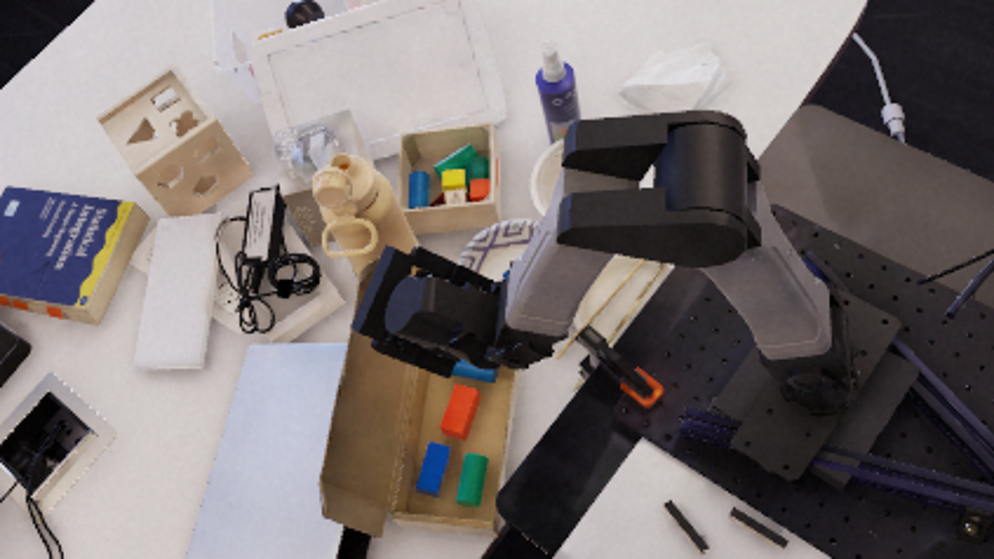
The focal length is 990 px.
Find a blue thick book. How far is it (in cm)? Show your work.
Position in the image: (59, 231)
Opposite edges: (40, 314), (64, 193)
Apparent span = sqrt((64 - 40)^2 + (314 - 193)^2) = 123 px
Physical span: about 19.3 cm
Distance from the camera = focal length * physical span / apparent span = 990 * 19.3 / 123 = 155.3 cm
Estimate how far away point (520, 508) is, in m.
1.02
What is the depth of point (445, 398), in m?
1.25
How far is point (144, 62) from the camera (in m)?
1.64
